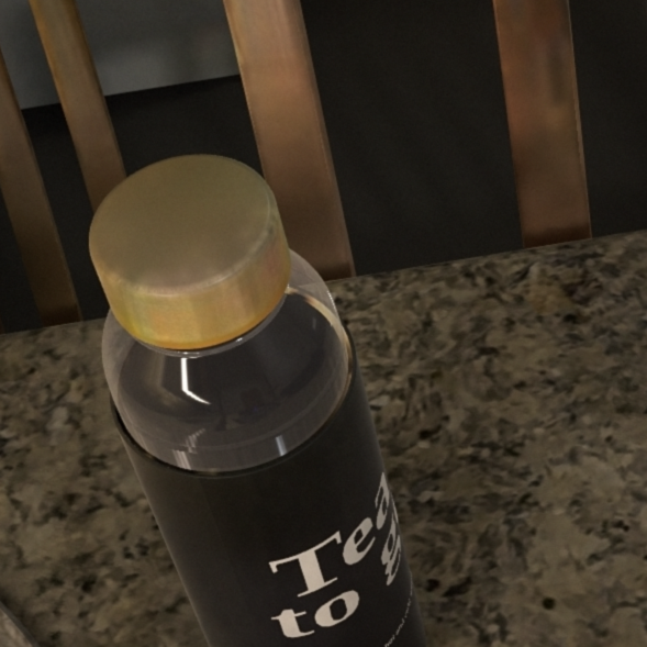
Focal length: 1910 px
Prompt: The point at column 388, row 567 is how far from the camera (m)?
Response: 0.592 m

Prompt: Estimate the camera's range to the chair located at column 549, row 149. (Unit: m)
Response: 0.954 m

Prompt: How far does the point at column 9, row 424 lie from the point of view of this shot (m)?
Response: 0.758 m

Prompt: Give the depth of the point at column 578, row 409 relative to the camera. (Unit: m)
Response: 0.717 m

